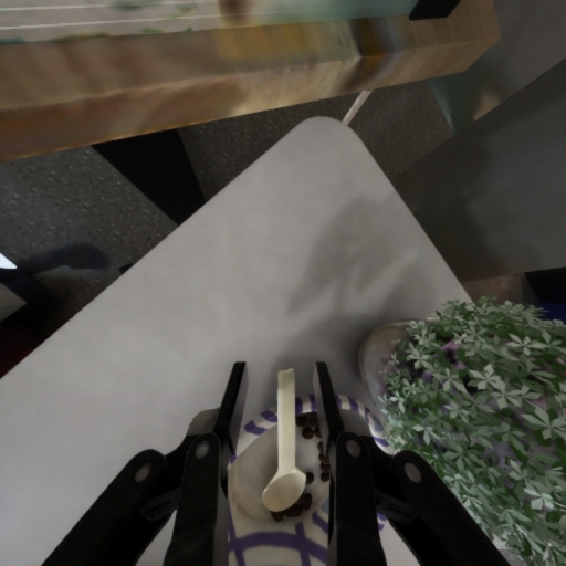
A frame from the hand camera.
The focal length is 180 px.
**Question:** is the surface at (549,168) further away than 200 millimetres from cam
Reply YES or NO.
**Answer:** YES.

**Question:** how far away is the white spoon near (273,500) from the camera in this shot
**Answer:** 145 millimetres.

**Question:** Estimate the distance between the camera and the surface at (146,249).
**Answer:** 747 millimetres.

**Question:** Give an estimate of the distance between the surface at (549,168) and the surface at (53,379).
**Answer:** 783 millimetres.

